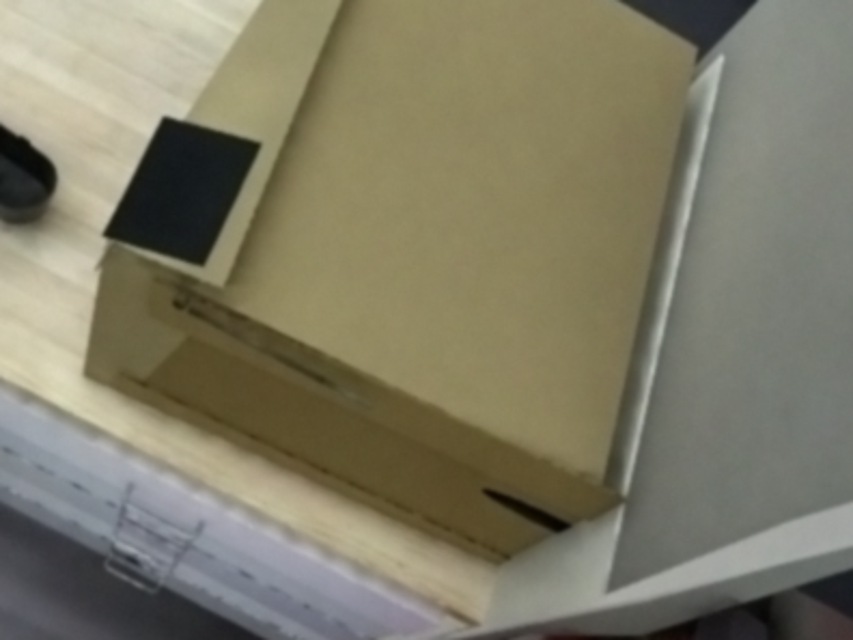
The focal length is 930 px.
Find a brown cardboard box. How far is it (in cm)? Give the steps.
Position in the image: (442, 160)
Edge pixels: (200, 93), (643, 298)
Size in the image = √((643 − 200)² + (298 − 93)²) = 488 px
Real size ≈ 55.9 cm
Depth = focal length × real size ÷ size in the image = 930 × 55.9 ÷ 488 = 106.5 cm
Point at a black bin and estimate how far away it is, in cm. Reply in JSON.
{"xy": [35, 177], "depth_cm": 127.3}
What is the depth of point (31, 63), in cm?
136.8
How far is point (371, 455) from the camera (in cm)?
105.9
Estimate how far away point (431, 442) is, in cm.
97.2
